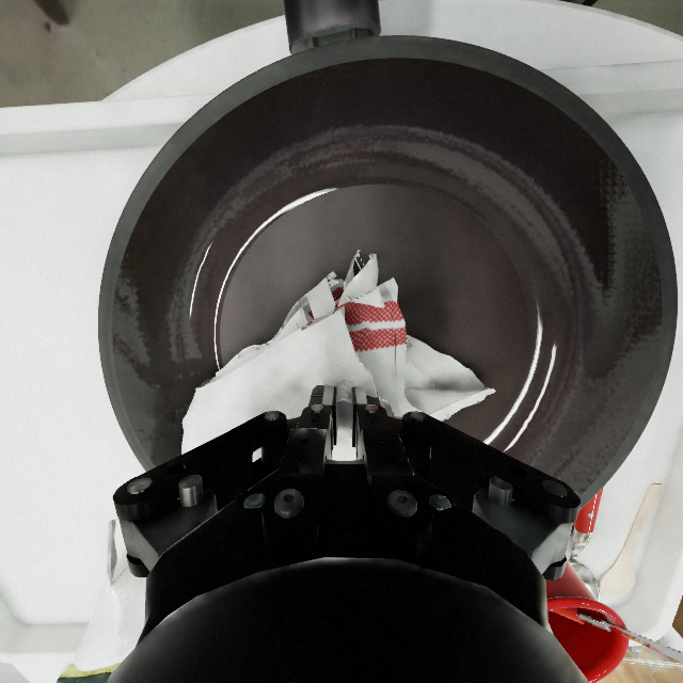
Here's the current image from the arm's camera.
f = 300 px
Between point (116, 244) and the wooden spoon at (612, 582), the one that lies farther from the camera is the wooden spoon at (612, 582).
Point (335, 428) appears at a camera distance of 137 millimeters.
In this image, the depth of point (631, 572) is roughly 281 millimeters.
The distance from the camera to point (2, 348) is 223 millimeters.
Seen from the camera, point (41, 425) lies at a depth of 242 millimeters.
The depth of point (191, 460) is 95 millimeters.
